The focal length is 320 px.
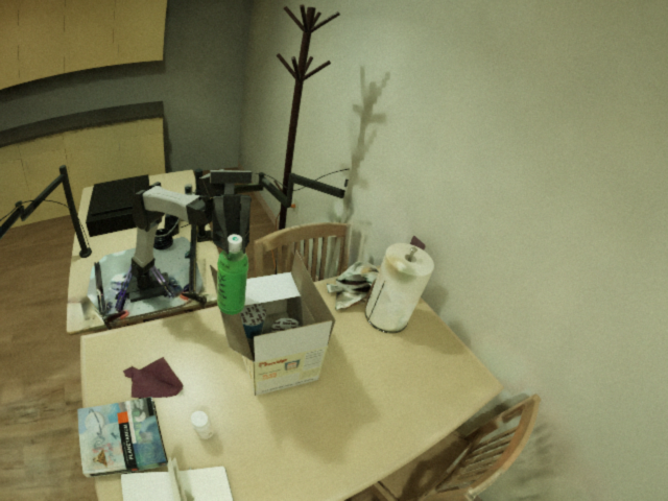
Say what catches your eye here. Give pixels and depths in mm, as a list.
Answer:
- chair (292,234): 1354 mm
- snack bag (352,288): 1274 mm
- textbook (101,430): 590 mm
- box (280,367): 784 mm
- green bottle (232,294): 663 mm
- paper towel roll (404,272): 951 mm

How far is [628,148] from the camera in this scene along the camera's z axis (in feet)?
1.794

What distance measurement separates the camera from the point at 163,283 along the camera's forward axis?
1100 mm

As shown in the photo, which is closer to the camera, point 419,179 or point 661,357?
point 661,357

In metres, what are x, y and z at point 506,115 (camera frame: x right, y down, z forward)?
(0.559, -0.437, 0.862)

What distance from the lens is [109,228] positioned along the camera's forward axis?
4.238ft

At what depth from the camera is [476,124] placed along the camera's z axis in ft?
3.196

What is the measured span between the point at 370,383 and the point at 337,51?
5.517ft

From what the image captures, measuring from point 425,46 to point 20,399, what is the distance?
2773 mm

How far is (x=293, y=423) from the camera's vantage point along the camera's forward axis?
788 millimetres

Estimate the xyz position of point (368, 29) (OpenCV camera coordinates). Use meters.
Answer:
(0.174, -1.098, 1.315)

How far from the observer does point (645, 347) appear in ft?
1.821

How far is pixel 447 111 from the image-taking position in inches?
42.06

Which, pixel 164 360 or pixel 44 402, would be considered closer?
pixel 164 360

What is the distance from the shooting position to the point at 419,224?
52.22 inches

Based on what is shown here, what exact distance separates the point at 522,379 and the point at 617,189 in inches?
28.66

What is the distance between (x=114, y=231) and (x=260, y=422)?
118.6 centimetres

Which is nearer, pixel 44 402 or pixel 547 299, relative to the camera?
pixel 547 299
